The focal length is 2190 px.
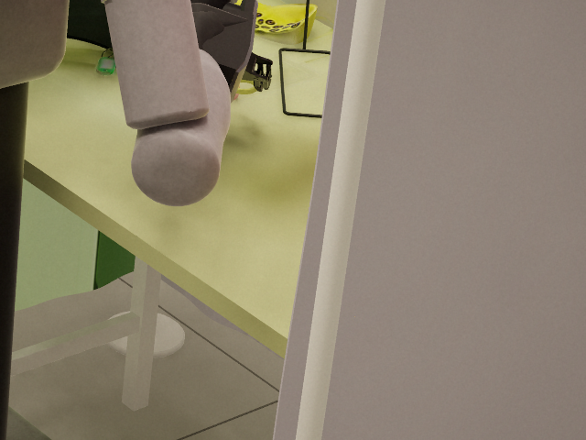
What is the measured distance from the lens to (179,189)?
2.145m

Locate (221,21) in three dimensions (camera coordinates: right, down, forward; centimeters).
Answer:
(-7.7, -21.3, 235.7)

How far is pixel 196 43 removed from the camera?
2.149 m

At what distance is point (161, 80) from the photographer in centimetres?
211.8

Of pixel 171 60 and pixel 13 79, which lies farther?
pixel 13 79

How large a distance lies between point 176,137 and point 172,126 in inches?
0.60

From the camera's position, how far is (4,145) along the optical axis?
2.428 m

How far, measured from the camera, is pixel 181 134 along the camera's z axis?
2126mm

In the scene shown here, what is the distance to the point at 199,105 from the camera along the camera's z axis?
84.03 inches

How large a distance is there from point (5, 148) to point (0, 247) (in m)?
0.128

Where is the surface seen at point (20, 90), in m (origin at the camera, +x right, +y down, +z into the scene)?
(-0.300, -0.143, 2.416)

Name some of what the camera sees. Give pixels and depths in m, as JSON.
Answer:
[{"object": "green key tag", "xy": [104, 63], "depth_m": 2.812}]

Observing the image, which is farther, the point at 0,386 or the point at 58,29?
the point at 0,386

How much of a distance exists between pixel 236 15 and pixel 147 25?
0.929 ft

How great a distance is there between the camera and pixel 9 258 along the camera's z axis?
251.4 cm

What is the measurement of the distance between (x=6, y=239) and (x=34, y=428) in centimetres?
50.6

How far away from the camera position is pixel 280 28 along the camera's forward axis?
9.710 feet

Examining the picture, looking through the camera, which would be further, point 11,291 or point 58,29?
point 11,291
